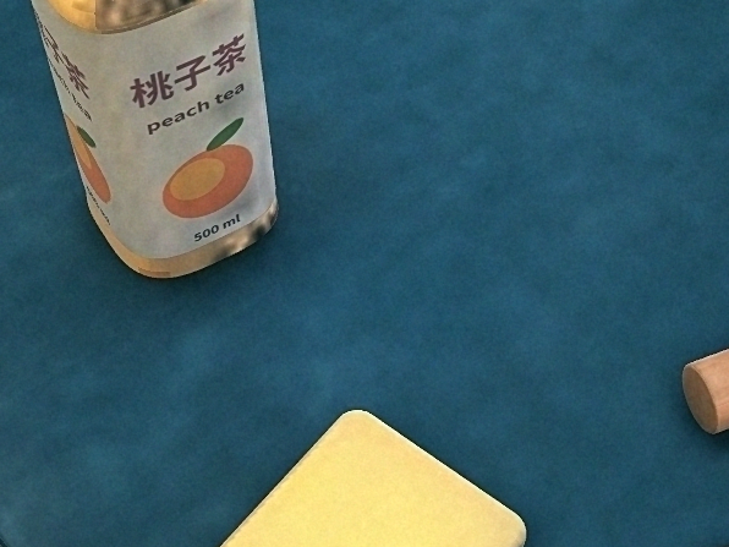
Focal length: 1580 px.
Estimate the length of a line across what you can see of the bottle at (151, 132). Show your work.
Actual size ≈ 6.8 cm
Edge pixels: (70, 142), (267, 119)
Size in the image = √((267 − 70)² + (142 − 119)²) = 198 px
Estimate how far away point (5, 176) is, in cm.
59.0
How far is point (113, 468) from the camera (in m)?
0.527
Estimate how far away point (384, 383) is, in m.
0.547
